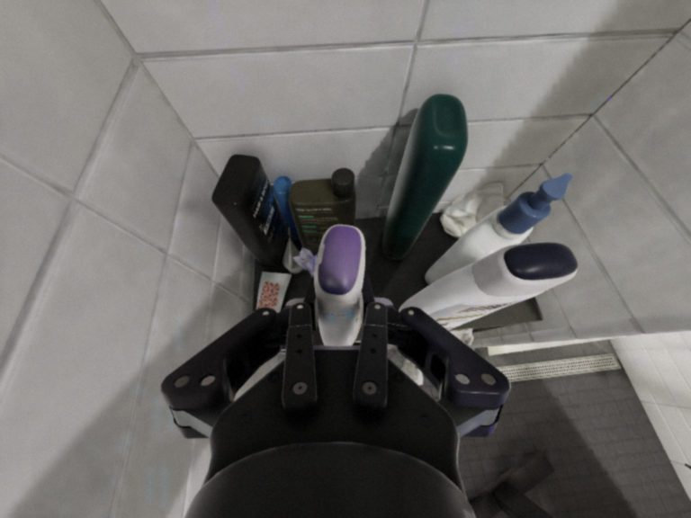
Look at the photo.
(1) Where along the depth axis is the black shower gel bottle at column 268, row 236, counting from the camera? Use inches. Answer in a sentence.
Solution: The z-distance from the camera to the black shower gel bottle at column 268, row 236 is 12.4 in.
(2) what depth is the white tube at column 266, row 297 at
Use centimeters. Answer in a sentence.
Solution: The white tube at column 266, row 297 is at a depth of 34.0 cm.
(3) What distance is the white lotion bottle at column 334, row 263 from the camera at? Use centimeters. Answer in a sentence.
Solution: In camera coordinates, the white lotion bottle at column 334, row 263 has a depth of 13.1 cm.
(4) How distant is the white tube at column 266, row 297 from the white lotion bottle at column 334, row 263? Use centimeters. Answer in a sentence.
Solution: Between the white lotion bottle at column 334, row 263 and the white tube at column 266, row 297, the distance is 24.2 cm.
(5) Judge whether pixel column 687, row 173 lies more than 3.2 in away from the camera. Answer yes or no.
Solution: Yes.
